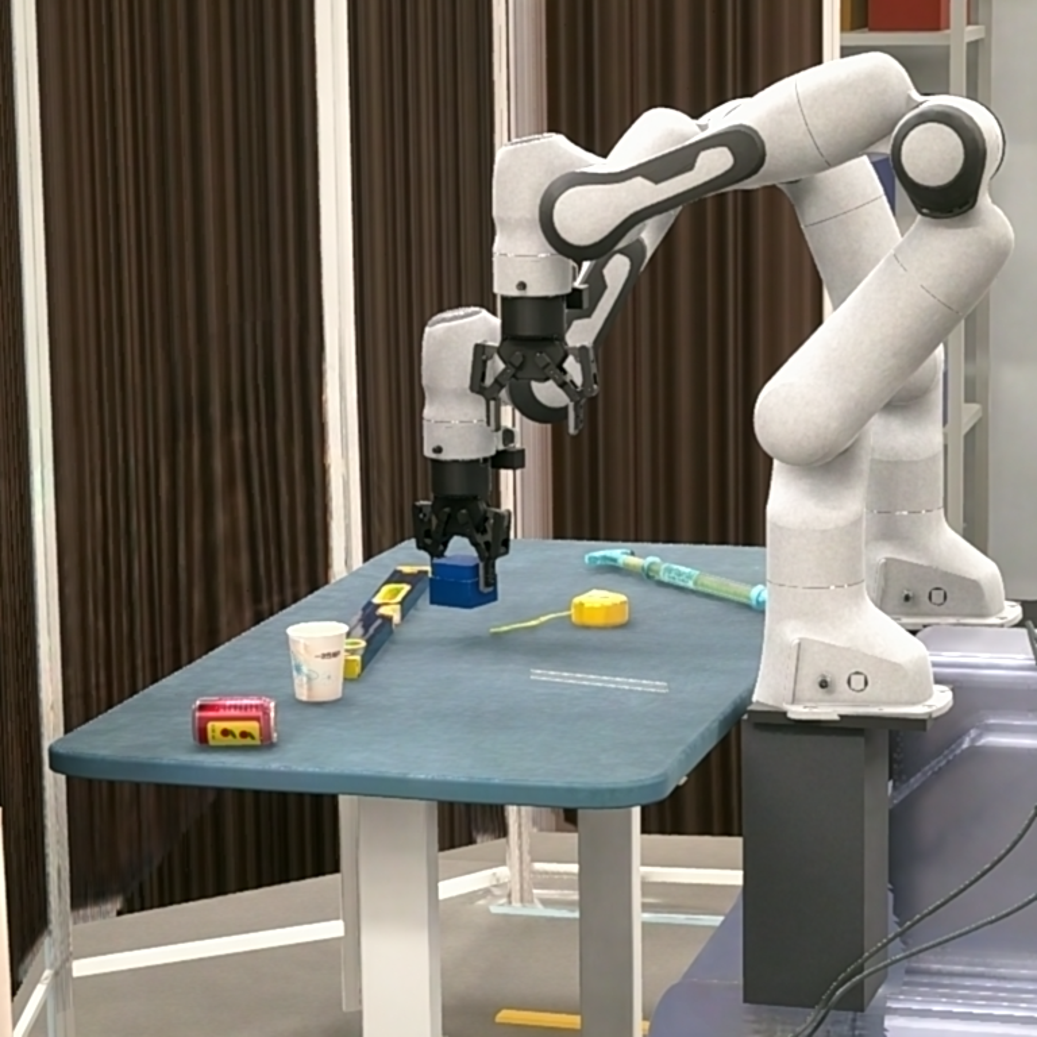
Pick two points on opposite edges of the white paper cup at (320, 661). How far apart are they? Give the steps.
Physical size ≈ 6.1 cm
Edge pixels: (291, 661), (344, 661)
Apparent size = 344 - 291 = 53 px
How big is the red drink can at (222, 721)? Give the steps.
Physical size ≈ 9.2 cm
Edge pixels: (191, 722), (276, 720)
Apparent size = sqrt((276 - 191)^2 + (722 - 720)^2) = 85 px
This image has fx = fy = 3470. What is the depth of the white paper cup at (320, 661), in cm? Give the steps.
Depth = focal length * physical size / apparent size = 3470 * 6.1 / 53 = 399.4 cm
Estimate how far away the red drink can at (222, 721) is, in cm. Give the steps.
Depth = focal length * physical size / apparent size = 3470 * 9.2 / 85 = 375.6 cm
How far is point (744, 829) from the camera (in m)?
3.91
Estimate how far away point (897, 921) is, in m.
4.08
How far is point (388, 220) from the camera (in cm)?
518.4
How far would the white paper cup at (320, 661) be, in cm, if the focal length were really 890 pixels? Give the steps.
Depth = focal length * physical size / apparent size = 890 * 6.1 / 53 = 102.4 cm
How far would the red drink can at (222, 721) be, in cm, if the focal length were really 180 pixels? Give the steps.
Depth = focal length * physical size / apparent size = 180 * 9.2 / 85 = 19.5 cm
